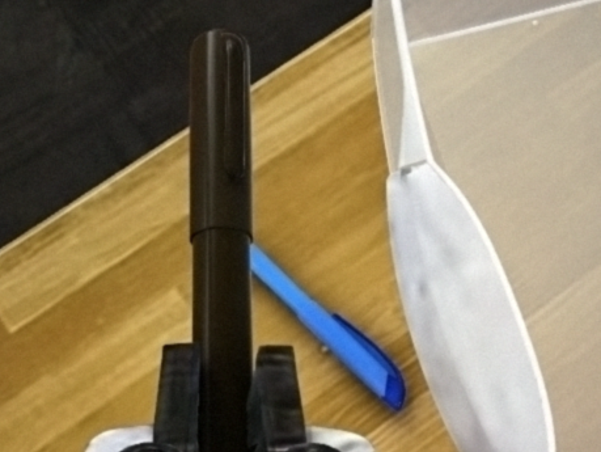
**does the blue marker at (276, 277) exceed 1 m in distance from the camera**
no

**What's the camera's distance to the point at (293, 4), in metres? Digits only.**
1.390

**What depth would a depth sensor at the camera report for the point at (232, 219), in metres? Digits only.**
0.199

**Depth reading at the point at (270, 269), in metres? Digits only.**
0.425

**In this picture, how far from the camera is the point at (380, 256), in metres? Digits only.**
0.439

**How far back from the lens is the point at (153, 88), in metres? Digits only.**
1.337

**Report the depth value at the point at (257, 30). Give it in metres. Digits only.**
1.373

